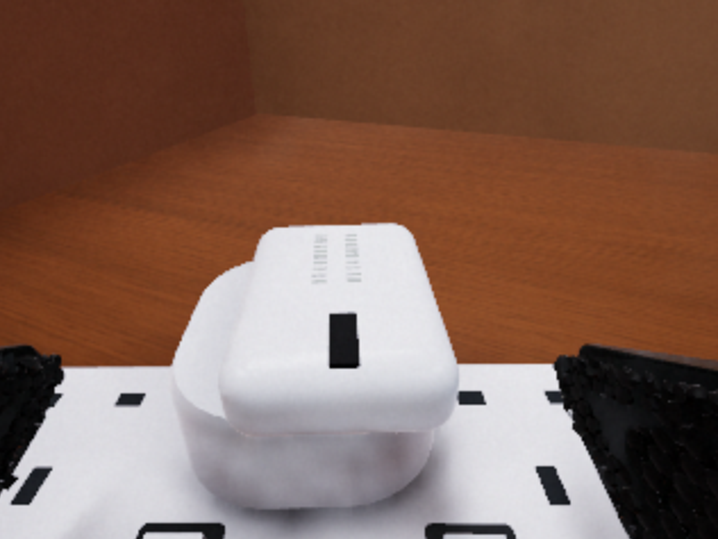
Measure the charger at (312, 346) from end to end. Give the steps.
Real size ≈ 5.8 cm
Opposite edges: (308, 227), (318, 506)
Size in the image = √((318 - 308)² + (506 - 227)²) = 279 px
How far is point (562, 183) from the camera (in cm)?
31.0
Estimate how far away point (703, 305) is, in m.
0.185
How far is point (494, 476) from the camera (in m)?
0.092
